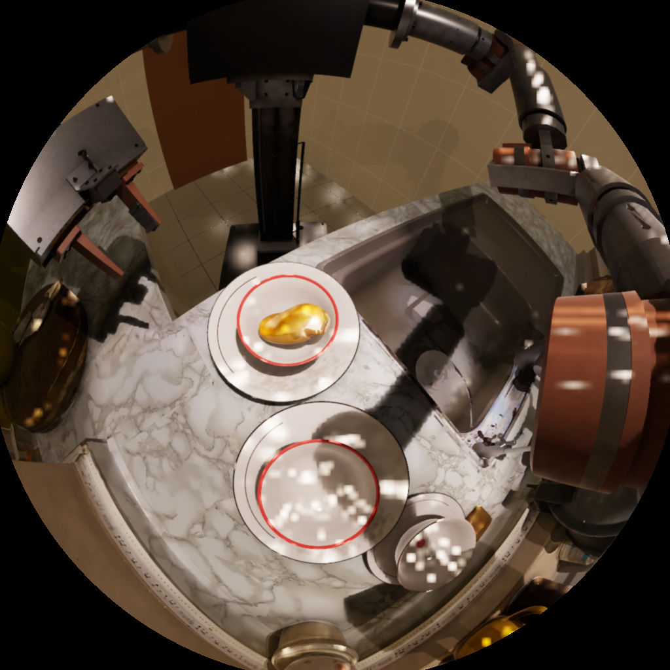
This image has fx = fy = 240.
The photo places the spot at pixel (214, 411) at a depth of 27 cm.
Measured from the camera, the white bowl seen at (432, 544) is 22 cm away.
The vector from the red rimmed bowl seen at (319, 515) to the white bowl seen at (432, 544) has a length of 17 cm.
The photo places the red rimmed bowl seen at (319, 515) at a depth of 22 cm.
